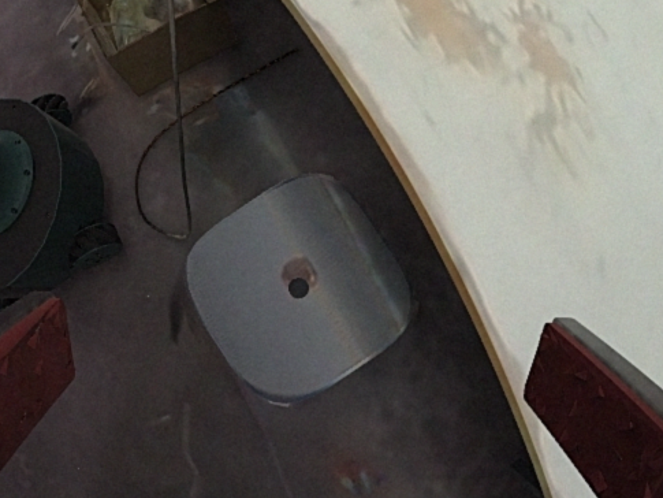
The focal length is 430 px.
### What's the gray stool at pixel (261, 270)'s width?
27.7 cm

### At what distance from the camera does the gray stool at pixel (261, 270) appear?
59.3 cm

